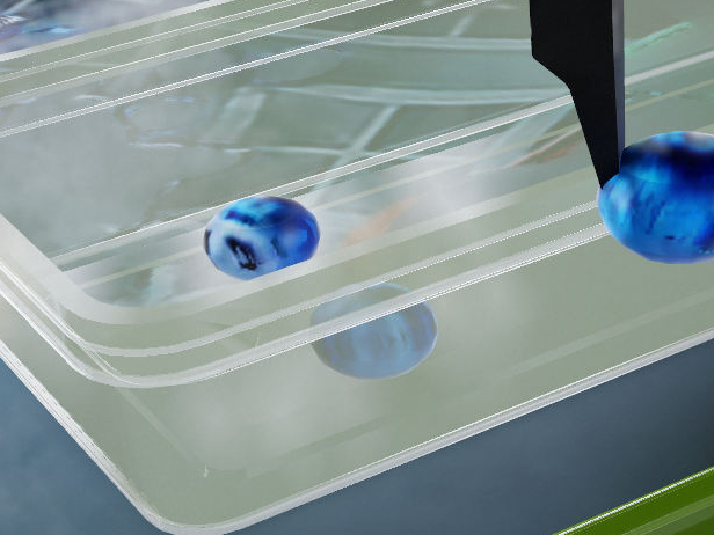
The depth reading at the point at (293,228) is 43.3 cm.
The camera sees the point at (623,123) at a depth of 29.2 cm.
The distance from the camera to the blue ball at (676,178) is 28.0 cm.
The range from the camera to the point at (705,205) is 27.8 cm.
